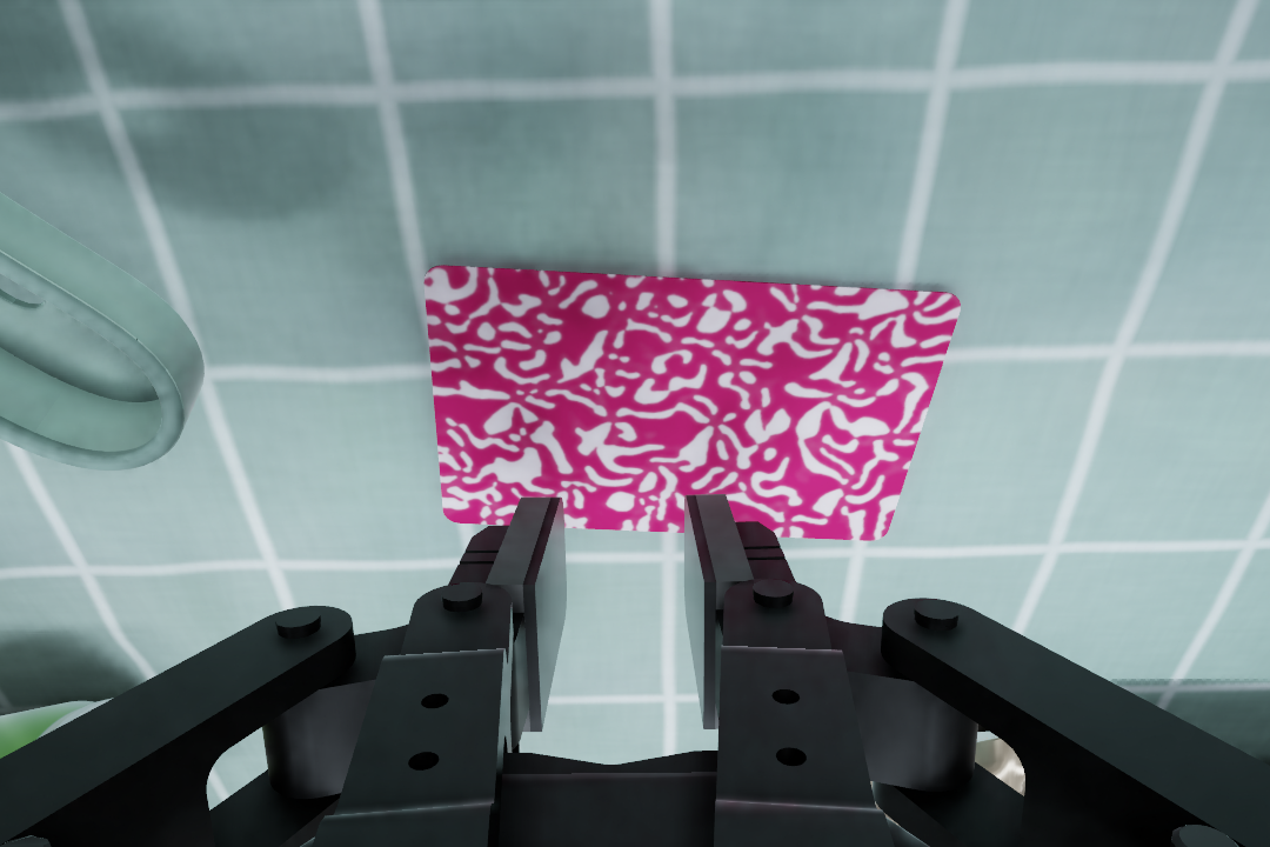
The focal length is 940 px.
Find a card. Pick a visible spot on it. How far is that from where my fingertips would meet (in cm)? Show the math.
Where the fingertips would meet: pixel (623, 565), depth ≈ 15.5 cm
Card: pixel (736, 355), depth ≈ 15.7 cm
Forward = object depth - fingertip depth = 15.7 - 15.5 = 0.2 cm
Right of the fingertips ≈ 1.9 cm
Down from the fingertips ≈ -3.5 cm
Straight-line distance = √(forward² + right² + down²) = √(0.2² + 1.9² + (-3.5)²) = 4.0 cm
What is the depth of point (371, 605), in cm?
19.8
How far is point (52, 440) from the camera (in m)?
0.114
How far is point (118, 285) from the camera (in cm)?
11.1
